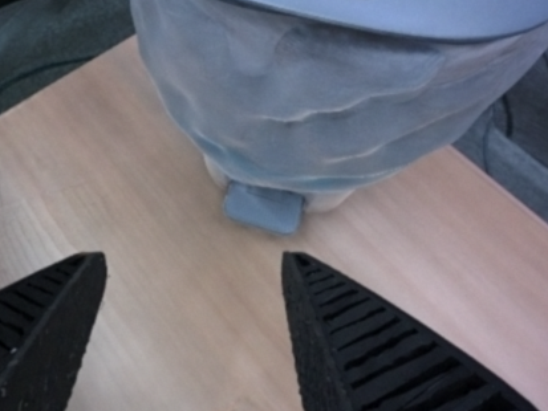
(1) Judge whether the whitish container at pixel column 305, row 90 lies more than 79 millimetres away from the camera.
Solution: yes
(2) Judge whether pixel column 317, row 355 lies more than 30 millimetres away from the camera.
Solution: yes
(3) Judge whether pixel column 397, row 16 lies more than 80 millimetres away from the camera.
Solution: yes
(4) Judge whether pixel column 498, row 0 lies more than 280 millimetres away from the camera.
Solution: no
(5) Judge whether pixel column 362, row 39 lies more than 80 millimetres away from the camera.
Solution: yes
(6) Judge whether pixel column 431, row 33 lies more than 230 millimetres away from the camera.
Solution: no
